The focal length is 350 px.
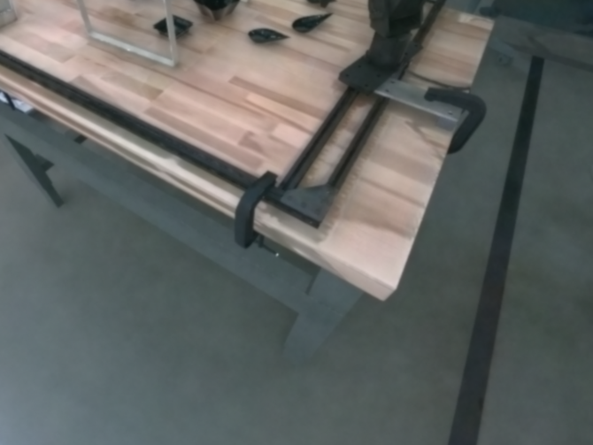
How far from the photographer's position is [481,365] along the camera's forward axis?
4.363 ft

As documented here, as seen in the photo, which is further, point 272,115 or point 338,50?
point 338,50

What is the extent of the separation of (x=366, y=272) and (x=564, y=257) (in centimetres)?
147.0

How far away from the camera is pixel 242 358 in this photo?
1.191 m

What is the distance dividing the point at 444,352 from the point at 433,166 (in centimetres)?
93.3

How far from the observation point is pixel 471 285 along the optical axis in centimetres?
147.6

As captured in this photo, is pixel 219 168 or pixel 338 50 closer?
pixel 219 168

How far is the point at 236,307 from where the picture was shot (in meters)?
1.268

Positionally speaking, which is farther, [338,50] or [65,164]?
[65,164]

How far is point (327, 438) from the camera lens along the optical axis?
1.136 meters

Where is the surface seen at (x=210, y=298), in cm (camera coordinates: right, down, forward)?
(-33.0, 25.5, 126.5)

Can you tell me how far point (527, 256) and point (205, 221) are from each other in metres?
1.358

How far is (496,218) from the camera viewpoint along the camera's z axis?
1662 millimetres

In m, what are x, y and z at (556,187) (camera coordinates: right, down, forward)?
(1.128, -0.194, 1.811)

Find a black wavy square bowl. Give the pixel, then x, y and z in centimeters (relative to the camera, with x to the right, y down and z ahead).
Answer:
(211,1), at (-20.8, -52.5, 74.3)

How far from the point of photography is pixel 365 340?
4.261 feet

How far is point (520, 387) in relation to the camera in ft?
4.326

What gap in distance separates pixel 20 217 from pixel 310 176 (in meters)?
1.367
